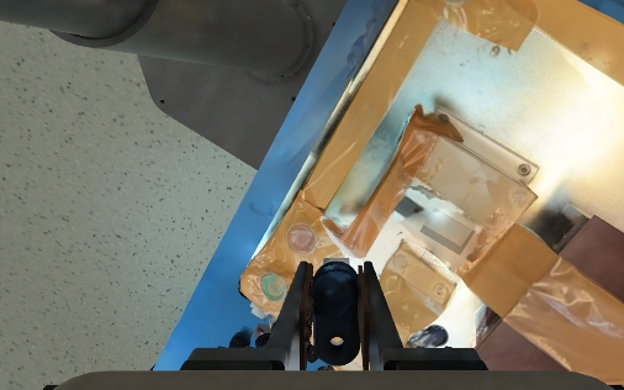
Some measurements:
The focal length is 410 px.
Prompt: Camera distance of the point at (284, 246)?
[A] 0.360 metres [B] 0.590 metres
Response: A

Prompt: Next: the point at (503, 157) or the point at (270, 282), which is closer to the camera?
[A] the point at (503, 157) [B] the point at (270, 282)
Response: A

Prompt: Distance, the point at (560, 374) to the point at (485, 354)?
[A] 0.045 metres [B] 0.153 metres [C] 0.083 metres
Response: B

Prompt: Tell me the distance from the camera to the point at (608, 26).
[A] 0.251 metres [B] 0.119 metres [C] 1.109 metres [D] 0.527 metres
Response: A

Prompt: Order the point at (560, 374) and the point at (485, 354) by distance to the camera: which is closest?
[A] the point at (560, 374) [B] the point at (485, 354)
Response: A

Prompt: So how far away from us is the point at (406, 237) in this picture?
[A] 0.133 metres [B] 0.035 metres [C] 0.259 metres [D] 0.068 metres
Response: C

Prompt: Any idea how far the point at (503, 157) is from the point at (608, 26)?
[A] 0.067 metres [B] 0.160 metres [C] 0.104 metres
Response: C

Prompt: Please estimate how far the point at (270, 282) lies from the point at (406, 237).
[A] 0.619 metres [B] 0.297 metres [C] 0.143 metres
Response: C

